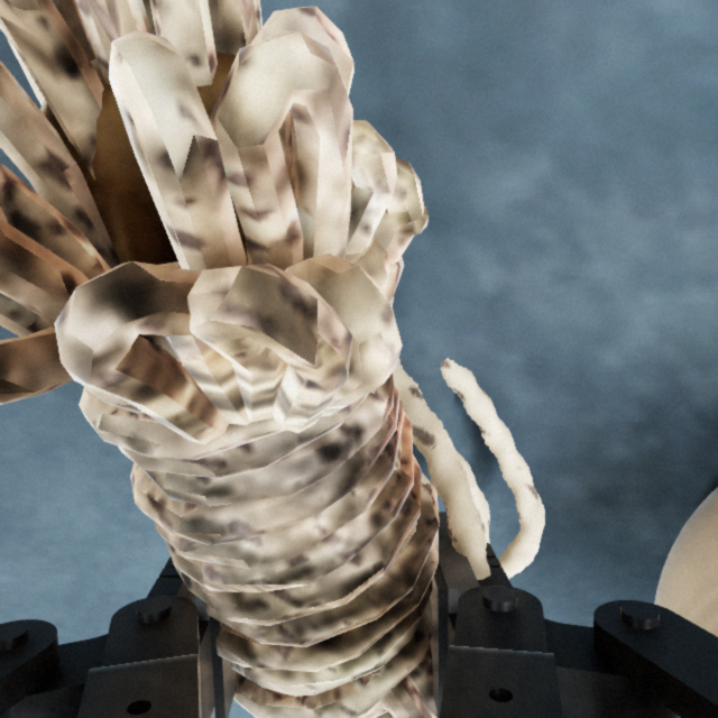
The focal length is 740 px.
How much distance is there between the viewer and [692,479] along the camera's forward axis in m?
0.20

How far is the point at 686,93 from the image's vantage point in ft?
0.45

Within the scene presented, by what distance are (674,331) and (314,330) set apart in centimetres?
13.9

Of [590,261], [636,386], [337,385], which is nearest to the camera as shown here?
[337,385]

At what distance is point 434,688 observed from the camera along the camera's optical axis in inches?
4.78

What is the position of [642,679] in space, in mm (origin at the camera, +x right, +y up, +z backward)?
(36, -40, -93)

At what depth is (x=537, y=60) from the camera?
0.13 metres

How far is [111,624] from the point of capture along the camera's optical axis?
0.10 metres

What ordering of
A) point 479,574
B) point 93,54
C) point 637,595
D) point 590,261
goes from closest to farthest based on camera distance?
1. point 93,54
2. point 479,574
3. point 590,261
4. point 637,595

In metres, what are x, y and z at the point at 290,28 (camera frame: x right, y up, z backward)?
(-0.006, 0.031, -0.069)

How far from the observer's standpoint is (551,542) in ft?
0.69

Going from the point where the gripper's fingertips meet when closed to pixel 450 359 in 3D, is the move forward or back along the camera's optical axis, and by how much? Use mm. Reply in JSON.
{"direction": "forward", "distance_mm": 24}

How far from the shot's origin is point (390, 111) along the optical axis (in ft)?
0.44

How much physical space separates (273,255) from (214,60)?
0.073 feet

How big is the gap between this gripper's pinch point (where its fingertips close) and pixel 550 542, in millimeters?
88

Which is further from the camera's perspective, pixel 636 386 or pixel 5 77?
pixel 636 386

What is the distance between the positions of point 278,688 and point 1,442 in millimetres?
100

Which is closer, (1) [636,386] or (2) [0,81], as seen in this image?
(2) [0,81]

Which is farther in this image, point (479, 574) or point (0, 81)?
point (479, 574)

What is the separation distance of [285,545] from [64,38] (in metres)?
0.06

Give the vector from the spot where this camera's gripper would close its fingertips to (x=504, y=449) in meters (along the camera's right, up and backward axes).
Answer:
(0.039, 0.021, -0.025)

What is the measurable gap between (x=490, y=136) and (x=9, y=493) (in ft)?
0.47

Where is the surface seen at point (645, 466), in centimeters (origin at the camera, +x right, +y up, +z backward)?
(7.5, -2.8, -19.3)

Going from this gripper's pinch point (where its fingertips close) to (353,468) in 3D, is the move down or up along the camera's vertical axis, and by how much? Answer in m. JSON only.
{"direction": "up", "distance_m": 0.028}

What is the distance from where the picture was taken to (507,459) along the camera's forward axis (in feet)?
0.56

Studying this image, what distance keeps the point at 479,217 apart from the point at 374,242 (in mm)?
68

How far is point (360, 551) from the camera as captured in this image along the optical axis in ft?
0.34
